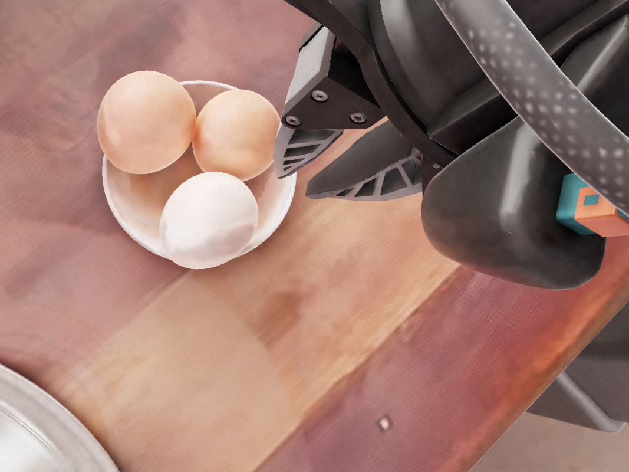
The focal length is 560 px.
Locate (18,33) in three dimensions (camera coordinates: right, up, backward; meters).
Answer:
(-0.181, 0.124, -0.350)

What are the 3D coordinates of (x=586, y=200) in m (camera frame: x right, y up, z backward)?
(0.053, 0.007, -0.109)

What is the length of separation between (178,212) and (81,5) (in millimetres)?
176

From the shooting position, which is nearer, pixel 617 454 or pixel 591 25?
pixel 591 25

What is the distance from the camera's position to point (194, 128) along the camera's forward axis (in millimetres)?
295

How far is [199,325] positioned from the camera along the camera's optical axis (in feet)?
1.09

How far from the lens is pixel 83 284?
1.081ft

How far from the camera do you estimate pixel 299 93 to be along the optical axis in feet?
0.61

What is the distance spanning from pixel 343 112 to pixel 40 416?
0.25 metres

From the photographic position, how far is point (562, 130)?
7.4 cm

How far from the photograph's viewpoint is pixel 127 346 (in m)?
0.33

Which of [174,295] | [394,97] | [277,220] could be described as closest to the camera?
[394,97]

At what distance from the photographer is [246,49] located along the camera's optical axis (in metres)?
0.37

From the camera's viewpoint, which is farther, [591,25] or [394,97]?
[394,97]

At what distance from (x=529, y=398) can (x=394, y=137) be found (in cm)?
21.9

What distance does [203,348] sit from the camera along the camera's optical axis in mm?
332

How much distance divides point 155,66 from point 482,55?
31.6 cm
